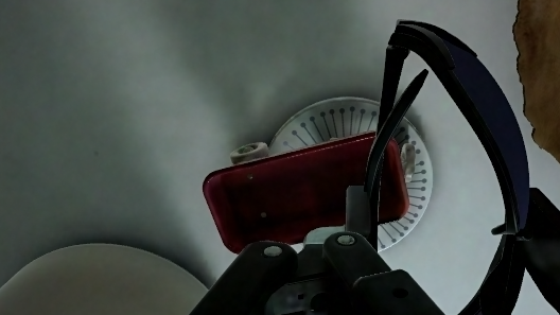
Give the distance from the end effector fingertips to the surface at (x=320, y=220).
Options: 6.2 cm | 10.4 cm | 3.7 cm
10.4 cm
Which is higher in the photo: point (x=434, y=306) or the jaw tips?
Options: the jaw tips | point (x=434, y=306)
the jaw tips
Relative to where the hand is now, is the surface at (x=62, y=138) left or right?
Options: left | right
left
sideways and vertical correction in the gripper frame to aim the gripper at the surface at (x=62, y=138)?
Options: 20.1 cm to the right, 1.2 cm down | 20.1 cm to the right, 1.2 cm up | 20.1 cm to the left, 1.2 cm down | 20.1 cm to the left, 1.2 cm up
20.1 cm to the left, 1.2 cm down
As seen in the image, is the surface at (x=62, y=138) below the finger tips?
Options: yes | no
no
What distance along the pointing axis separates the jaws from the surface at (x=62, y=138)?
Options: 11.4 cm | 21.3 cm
11.4 cm
